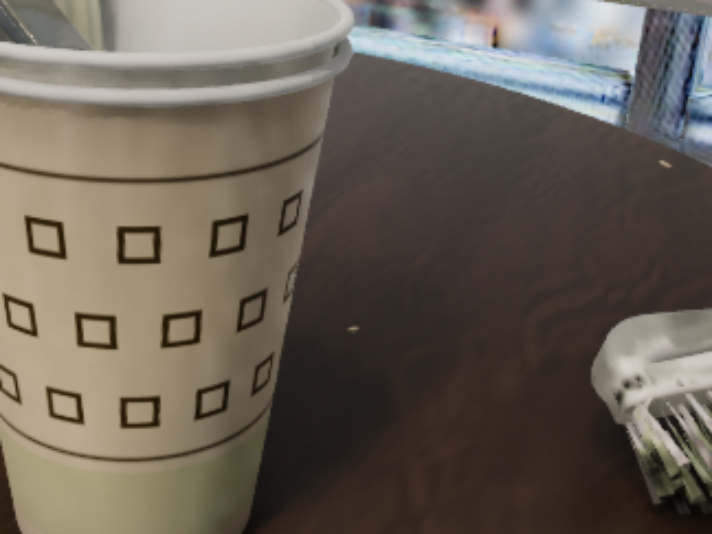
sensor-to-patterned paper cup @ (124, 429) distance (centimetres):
20.7
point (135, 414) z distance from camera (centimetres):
20.6
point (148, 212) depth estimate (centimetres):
18.2
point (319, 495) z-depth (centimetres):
26.4
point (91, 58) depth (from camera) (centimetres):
16.3
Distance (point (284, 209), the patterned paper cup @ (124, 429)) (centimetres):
5.4
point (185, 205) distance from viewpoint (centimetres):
18.4
